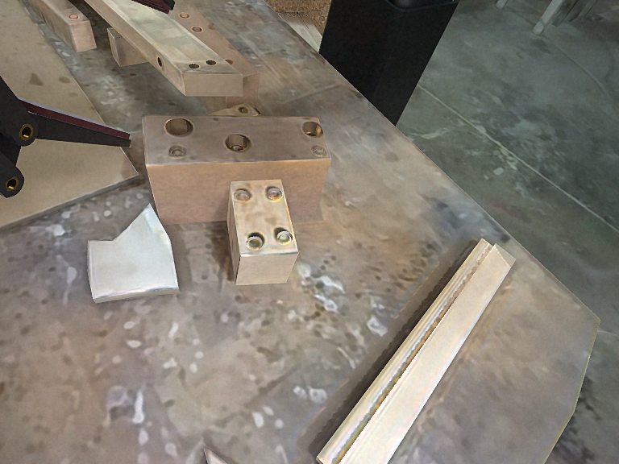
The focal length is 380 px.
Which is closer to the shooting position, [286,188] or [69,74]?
[286,188]

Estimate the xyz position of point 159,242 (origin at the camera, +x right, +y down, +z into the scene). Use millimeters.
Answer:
(-133, 9, 338)

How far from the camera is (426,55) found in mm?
702

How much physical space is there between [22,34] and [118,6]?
18.1 centimetres

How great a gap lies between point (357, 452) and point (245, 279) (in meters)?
0.16

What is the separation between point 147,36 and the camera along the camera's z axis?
0.34 metres

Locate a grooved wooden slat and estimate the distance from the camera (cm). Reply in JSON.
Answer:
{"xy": [429, 348], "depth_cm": 32.8}

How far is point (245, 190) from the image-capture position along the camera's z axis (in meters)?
0.33

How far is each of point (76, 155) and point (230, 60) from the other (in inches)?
7.29

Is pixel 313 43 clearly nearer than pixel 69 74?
No

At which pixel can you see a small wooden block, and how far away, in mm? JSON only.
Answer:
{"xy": [261, 242], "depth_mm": 312}

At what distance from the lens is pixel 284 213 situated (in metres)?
0.33

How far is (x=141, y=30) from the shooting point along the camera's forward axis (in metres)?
0.34

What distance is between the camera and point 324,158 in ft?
1.11

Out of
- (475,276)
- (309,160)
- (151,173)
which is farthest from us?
(475,276)

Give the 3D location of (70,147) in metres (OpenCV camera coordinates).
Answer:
(-0.237, -0.084, 0.379)

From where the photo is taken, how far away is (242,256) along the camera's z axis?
29.8cm

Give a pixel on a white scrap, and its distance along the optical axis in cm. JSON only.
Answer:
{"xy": [146, 269], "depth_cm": 32.2}

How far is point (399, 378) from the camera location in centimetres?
31.5

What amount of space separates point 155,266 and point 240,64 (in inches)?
9.23
